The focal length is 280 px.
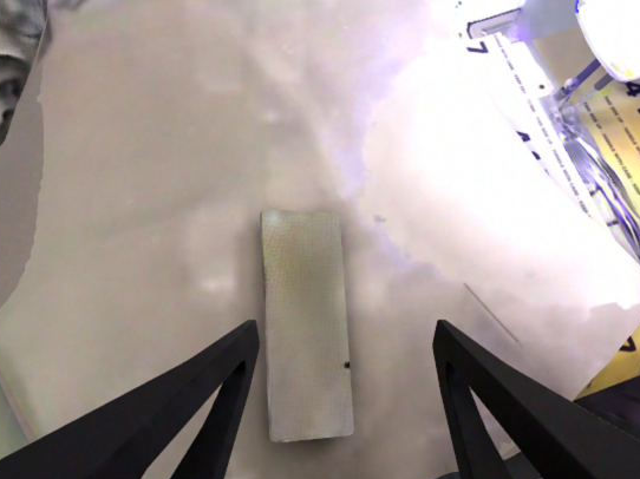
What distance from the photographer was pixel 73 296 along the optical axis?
21.0cm

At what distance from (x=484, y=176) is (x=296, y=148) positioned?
5.52 inches

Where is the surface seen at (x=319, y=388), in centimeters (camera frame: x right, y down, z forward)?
(0.1, 8.4, 15.7)

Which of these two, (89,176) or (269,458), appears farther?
(89,176)

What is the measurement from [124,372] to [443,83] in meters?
0.309

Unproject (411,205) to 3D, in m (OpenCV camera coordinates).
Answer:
(0.067, -0.024, 0.197)

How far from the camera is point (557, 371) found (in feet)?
0.527

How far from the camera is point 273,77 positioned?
23.6 centimetres

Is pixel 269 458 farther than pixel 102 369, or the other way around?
pixel 102 369

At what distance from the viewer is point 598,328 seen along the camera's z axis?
163 mm

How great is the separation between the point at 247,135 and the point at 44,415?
0.231 m

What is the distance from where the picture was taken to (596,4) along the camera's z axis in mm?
163

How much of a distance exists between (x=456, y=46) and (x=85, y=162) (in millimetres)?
308

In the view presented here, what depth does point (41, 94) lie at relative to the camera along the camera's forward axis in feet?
0.859

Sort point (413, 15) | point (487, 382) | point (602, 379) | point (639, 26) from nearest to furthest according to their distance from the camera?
point (487, 382) → point (639, 26) → point (602, 379) → point (413, 15)

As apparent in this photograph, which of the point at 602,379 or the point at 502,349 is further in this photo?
the point at 602,379

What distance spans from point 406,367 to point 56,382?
0.750 feet

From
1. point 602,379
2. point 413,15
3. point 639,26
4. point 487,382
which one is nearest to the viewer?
point 487,382

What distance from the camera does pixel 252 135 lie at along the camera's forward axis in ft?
0.738

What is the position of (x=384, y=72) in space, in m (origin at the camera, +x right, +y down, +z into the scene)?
(0.053, -0.134, 0.225)

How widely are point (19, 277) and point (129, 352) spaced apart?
0.104 m

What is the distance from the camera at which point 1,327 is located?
0.691 feet

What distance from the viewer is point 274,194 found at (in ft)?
0.692
